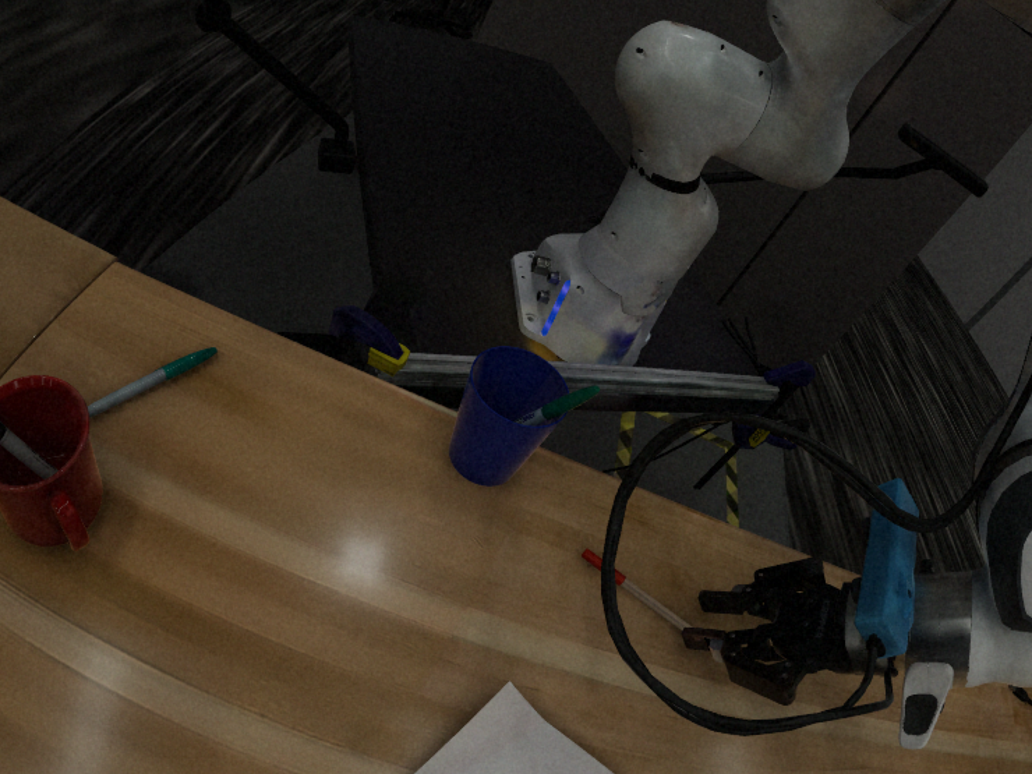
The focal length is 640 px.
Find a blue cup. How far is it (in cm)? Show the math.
Position in the image: (523, 389)
Endpoints: (490, 486), (530, 351)
Apparent span = √((530 − 490)² + (486 − 351)²) = 141 px
True span ≈ 11.5 cm
Depth = focal length × true span / apparent span = 640 × 11.5 / 141 = 52.2 cm
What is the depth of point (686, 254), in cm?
64.3
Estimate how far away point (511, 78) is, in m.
1.272
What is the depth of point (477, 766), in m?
0.369
